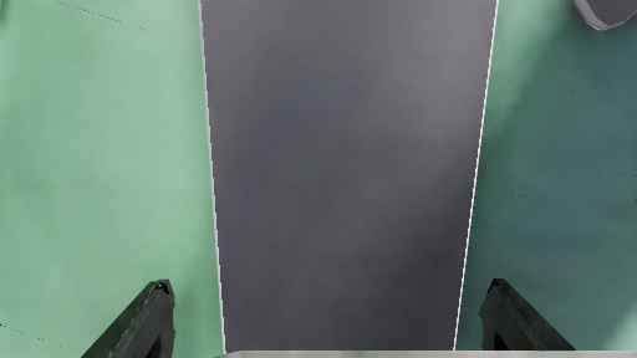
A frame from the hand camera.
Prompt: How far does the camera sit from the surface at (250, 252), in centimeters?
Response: It's 13.6 centimeters away.

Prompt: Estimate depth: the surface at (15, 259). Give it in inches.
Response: It's 5.4 inches away.

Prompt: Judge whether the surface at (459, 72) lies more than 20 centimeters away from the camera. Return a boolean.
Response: False

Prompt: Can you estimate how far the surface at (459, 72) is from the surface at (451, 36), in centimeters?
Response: They're about 1.1 centimeters apart.

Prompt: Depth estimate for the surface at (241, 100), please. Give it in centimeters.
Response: Its depth is about 12.1 centimeters.

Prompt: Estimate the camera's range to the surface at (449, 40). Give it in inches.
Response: 4.7 inches from the camera.

